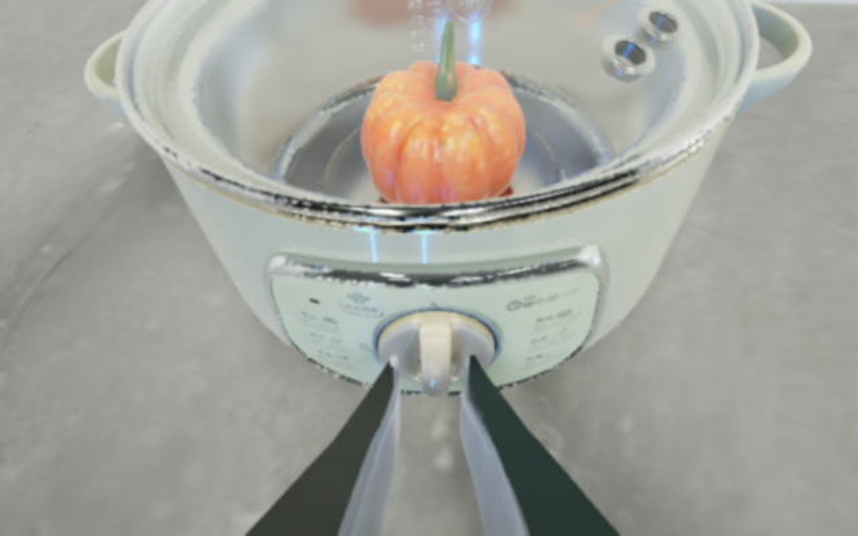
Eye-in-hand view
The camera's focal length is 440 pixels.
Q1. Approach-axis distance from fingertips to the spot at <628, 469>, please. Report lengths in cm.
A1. ~1.1 centimetres.

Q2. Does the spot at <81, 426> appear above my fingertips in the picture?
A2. No.

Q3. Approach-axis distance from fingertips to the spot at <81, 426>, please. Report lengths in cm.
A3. ~3.7 centimetres.

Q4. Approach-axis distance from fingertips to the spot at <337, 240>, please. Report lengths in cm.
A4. ~1.1 centimetres.

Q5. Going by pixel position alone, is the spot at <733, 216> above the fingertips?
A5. Yes.

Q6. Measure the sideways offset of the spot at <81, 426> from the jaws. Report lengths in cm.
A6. 17.7 centimetres left.

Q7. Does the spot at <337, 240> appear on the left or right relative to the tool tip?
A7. Left.

